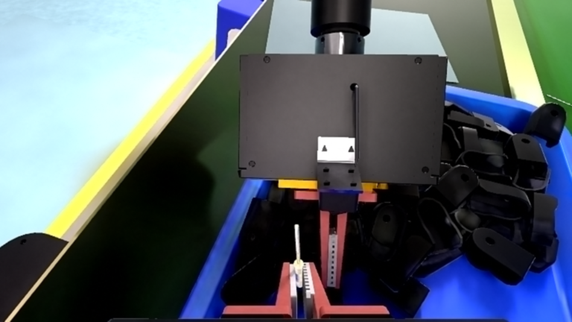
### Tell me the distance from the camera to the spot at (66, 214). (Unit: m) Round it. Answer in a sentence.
The camera is separated from the spot at (66, 214) by 1.12 meters.

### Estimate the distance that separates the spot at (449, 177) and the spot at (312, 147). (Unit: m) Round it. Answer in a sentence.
The spot at (449, 177) and the spot at (312, 147) are 0.14 meters apart.

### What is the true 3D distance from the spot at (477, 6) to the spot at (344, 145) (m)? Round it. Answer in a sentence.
The distance separating the spot at (477, 6) and the spot at (344, 145) is roughly 0.65 meters.

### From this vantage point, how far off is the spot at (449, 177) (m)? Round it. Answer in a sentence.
The z-distance from the camera to the spot at (449, 177) is 0.28 meters.

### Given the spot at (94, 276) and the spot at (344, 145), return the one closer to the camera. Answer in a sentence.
In the depth comparison of the spot at (94, 276) and the spot at (344, 145), the closer one is the spot at (344, 145).

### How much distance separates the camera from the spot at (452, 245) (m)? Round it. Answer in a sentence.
The spot at (452, 245) sits 0.27 meters from the camera.

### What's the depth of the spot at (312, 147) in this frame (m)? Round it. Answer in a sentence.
Seen from the camera, the spot at (312, 147) lies at a depth of 0.22 meters.

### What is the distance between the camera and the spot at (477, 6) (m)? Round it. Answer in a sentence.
Looking through the camera, the spot at (477, 6) is about 0.66 meters away.

